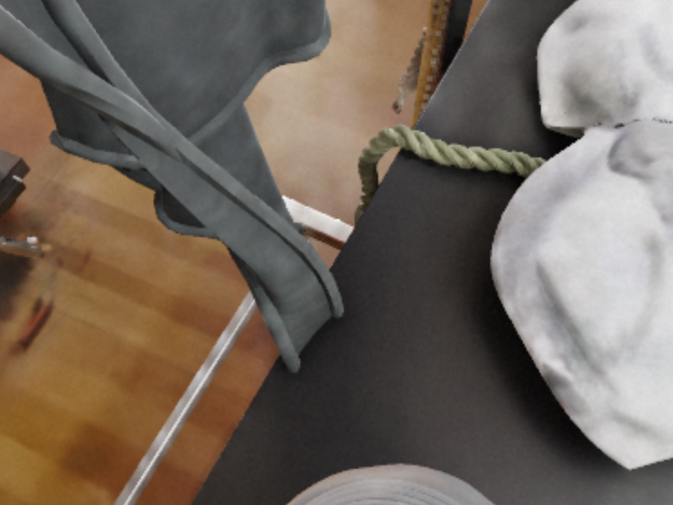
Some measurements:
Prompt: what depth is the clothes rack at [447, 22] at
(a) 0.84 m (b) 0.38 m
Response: b

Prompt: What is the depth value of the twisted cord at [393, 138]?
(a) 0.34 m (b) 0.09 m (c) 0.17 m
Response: a

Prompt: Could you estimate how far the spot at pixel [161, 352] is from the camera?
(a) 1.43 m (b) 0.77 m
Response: b

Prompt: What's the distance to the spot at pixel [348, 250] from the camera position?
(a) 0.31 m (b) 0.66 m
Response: a

